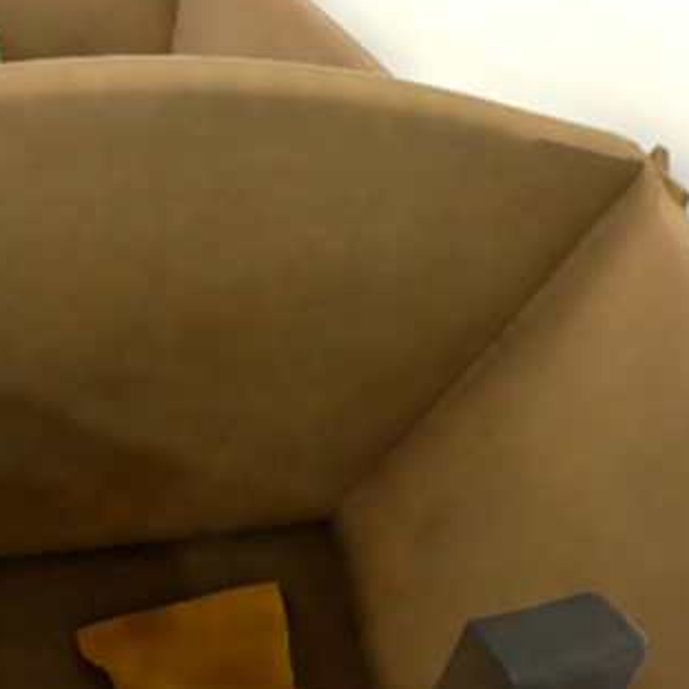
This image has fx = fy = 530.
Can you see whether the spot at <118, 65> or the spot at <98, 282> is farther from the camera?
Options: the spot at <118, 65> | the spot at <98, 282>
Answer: the spot at <98, 282>
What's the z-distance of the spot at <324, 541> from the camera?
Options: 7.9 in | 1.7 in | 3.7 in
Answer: 7.9 in
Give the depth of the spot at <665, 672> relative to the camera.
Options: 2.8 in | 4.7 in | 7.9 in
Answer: 2.8 in
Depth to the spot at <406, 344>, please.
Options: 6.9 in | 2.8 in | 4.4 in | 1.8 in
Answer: 4.4 in
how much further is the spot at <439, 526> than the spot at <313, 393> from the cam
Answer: 0.9 in
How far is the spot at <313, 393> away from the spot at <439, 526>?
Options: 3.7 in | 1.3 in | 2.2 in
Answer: 2.2 in
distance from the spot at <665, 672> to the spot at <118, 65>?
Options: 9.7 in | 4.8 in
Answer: 4.8 in
